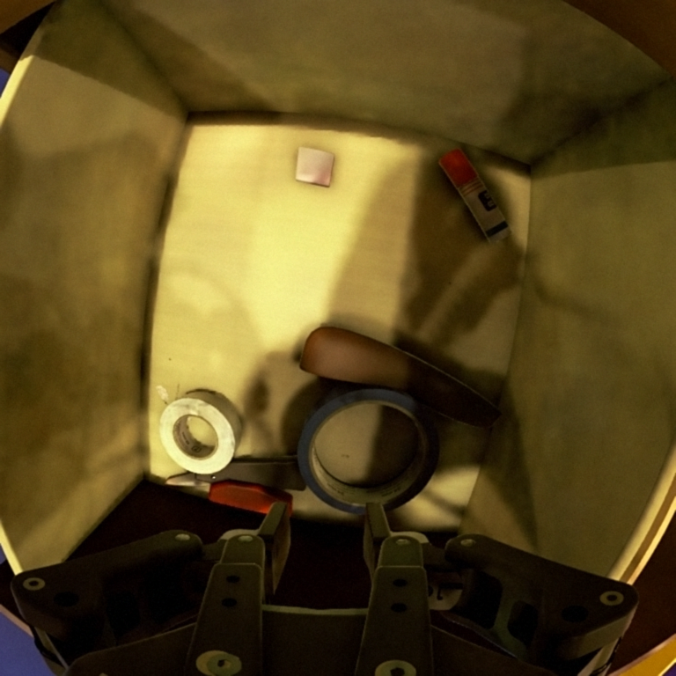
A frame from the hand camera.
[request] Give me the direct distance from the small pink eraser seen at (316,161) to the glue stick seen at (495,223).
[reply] 0.129m.
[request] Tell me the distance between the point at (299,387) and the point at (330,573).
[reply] 0.133m.
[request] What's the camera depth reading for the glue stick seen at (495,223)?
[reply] 0.196m.
